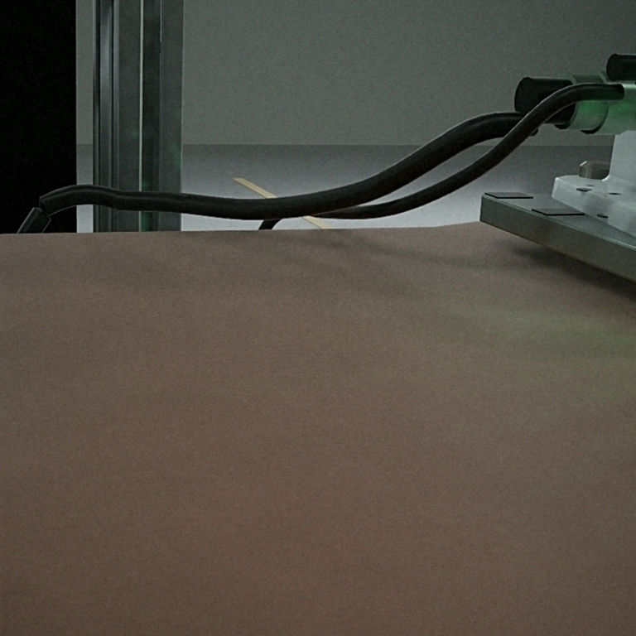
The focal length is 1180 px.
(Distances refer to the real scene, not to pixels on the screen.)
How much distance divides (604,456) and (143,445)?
11.0cm

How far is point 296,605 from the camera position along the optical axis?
20.8cm

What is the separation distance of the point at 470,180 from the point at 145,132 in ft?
1.066

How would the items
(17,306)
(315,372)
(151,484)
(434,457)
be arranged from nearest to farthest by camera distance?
(151,484) → (434,457) → (315,372) → (17,306)

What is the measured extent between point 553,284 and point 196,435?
0.217m

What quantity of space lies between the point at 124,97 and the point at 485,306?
34.6cm

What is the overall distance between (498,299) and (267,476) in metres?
0.192

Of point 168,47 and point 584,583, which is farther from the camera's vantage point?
point 168,47

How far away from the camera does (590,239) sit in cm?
45.0

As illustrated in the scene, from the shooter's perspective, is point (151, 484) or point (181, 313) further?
point (181, 313)

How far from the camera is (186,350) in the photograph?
352 mm

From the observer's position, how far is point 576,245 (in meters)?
0.459

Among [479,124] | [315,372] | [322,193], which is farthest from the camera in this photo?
[322,193]

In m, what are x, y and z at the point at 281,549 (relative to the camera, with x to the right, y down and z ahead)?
(-0.007, 0.045, 0.228)

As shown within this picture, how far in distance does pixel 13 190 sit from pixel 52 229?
4.0 centimetres

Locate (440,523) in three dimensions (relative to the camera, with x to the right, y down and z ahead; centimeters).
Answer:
(2.5, 4.2, 24.3)

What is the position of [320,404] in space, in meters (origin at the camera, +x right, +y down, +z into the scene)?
(0.001, 0.023, 0.311)

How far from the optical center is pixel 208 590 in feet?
0.694

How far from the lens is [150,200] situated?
53.3cm

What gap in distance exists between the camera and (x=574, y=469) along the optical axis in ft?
0.905

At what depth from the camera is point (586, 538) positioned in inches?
9.44

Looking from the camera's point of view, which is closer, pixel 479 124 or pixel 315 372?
pixel 315 372

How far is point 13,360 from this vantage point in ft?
1.098
